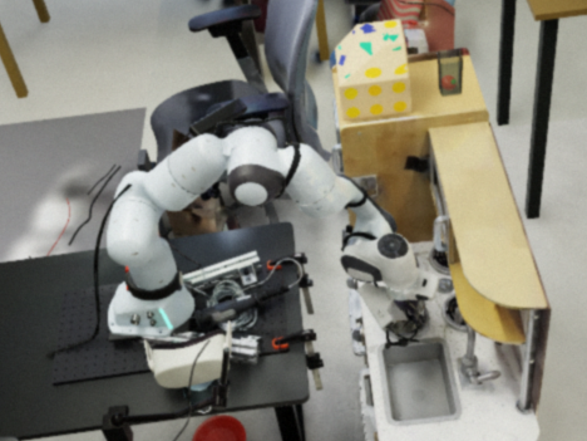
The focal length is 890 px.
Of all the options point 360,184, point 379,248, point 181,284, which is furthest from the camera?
point 360,184

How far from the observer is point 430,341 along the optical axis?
2347 millimetres

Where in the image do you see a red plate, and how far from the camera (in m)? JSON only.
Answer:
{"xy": [222, 430], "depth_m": 2.864}

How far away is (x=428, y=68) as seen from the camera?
2.458 m

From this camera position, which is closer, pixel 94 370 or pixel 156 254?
pixel 156 254

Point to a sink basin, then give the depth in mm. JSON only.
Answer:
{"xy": [428, 393], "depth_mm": 2314}

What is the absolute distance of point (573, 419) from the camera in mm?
2769

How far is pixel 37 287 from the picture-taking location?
2474mm

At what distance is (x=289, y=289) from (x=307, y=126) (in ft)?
2.972

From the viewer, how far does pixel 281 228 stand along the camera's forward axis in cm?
251.9

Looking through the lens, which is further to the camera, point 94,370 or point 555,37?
point 555,37

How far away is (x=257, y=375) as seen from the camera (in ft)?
7.128

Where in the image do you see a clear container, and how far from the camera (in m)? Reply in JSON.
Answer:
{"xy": [449, 59], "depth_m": 2.344}

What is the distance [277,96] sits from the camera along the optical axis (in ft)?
9.471

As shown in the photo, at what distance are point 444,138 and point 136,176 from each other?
0.787m

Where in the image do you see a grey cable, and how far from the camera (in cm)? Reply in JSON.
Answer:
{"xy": [212, 302], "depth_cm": 232.8}

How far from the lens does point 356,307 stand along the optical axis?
2.630 m

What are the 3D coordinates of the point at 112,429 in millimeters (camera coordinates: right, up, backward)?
(-419, -482, -2061)

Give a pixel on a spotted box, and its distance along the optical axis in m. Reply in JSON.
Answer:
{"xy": [363, 63], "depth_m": 2.257}

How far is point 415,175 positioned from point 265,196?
0.683m

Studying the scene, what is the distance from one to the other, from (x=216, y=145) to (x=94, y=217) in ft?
6.339

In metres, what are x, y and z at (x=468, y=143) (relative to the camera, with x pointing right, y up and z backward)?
(0.441, 0.193, -2.249)
